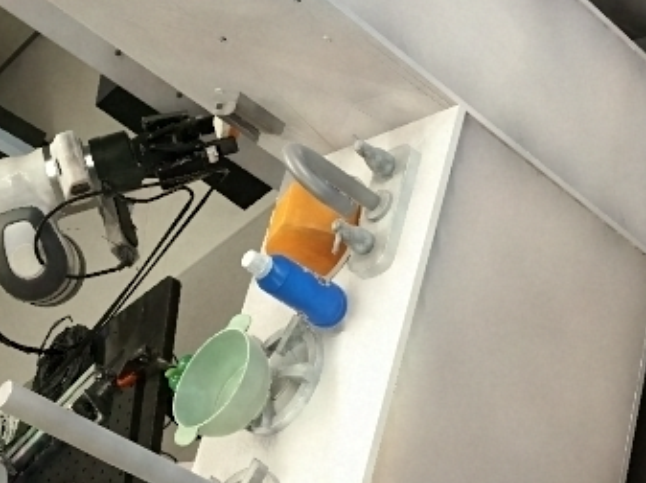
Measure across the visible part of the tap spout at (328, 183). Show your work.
True size ≈ 9.0 cm
Endpoints: (281, 151), (356, 203)
Size in the image = √((356 − 281)² + (203 − 151)²) = 91 px
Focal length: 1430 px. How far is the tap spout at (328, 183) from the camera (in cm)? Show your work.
Distance from the camera = focal length × true size ÷ size in the image = 1430 × 9.0 ÷ 91 = 141.4 cm
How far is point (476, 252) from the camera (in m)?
1.541
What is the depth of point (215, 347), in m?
1.550
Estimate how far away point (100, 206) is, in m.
1.744
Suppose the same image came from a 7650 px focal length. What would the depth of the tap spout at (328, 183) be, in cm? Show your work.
Distance from the camera = focal length × true size ÷ size in the image = 7650 × 9.0 ÷ 91 = 756.6 cm
